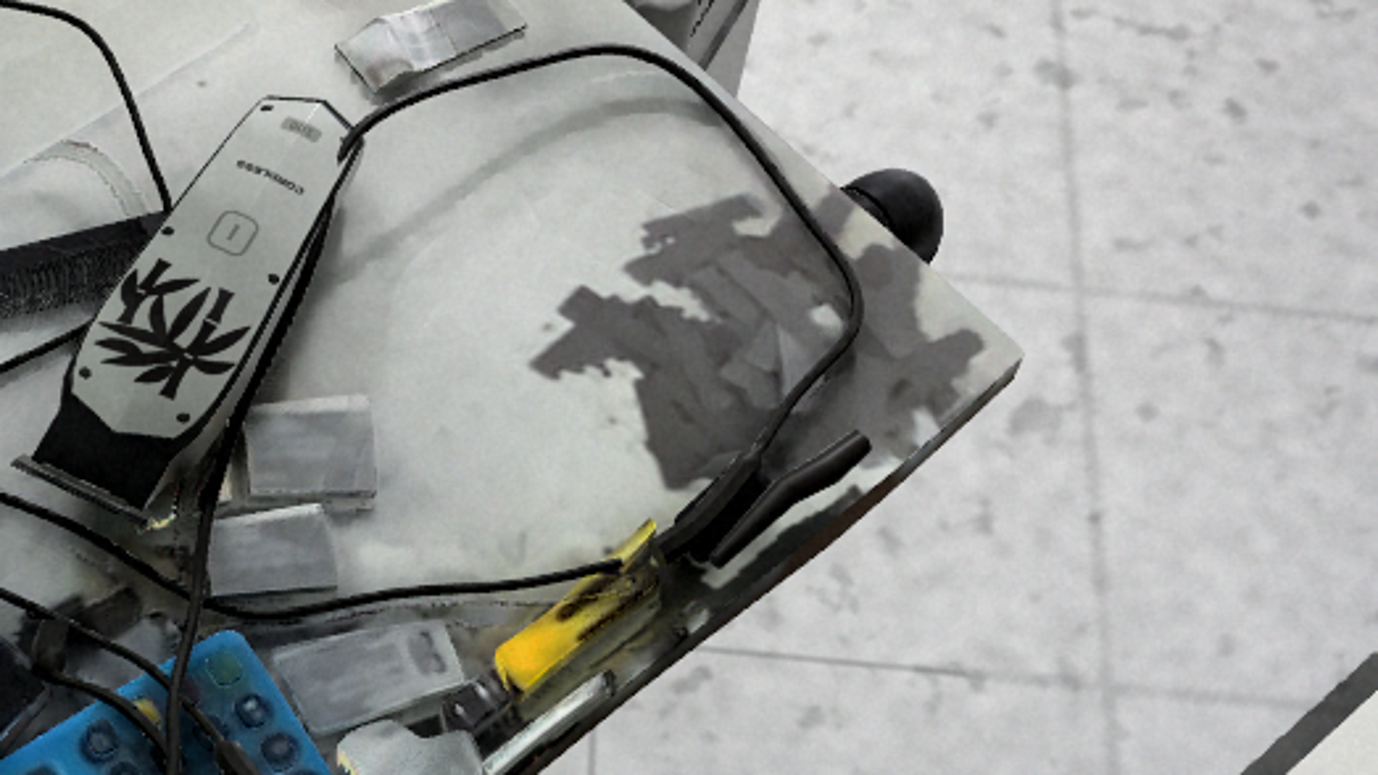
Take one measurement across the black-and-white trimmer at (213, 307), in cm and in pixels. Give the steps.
Actual size ≈ 4.3 cm
Opposite edges: (131, 262), (268, 338)
Apparent size = √((268 - 131)² + (338 - 262)²) = 157 px
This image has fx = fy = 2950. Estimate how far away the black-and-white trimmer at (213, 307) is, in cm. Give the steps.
Distance from the camera = focal length × actual size / apparent size = 2950 × 4.3 / 157 = 80.8 cm
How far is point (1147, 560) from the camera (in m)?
2.04
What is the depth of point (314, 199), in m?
0.85
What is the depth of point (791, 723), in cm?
193.1
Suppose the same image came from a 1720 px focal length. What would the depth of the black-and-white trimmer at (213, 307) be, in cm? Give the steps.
Distance from the camera = focal length × actual size / apparent size = 1720 × 4.3 / 157 = 47.1 cm
